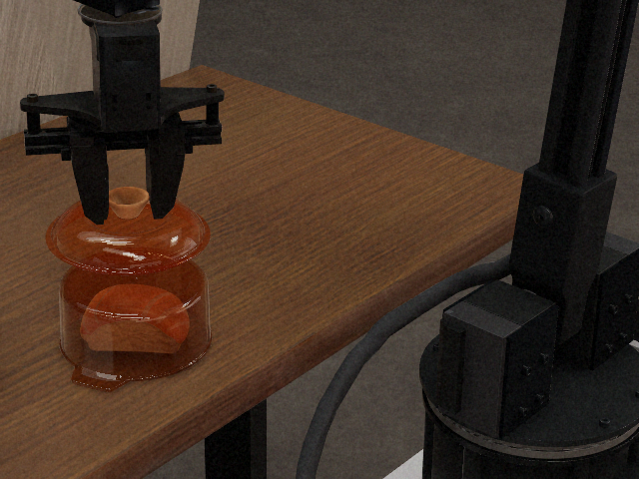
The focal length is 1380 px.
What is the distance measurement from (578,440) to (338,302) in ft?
0.94

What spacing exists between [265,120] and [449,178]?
16.3cm

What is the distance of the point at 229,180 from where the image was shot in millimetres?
955

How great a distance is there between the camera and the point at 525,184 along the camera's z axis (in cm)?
53.7

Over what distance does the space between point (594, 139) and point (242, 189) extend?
0.45m

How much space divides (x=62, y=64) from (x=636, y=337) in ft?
1.53

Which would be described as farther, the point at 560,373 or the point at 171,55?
the point at 171,55

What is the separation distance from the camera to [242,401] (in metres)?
0.73

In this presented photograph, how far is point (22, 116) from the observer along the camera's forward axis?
1.01m

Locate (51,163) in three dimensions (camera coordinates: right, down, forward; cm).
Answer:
(-18.9, -5.4, 97.1)

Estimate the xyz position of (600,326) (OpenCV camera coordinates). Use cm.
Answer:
(11.8, 3.7, 57.8)

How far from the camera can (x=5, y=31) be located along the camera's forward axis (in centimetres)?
97.7

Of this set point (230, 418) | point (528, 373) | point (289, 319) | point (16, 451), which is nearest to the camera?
point (528, 373)

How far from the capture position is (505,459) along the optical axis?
0.55 meters

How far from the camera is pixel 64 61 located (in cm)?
103.0

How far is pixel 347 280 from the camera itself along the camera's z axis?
83.5 centimetres

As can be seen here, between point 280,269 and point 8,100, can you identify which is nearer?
point 280,269
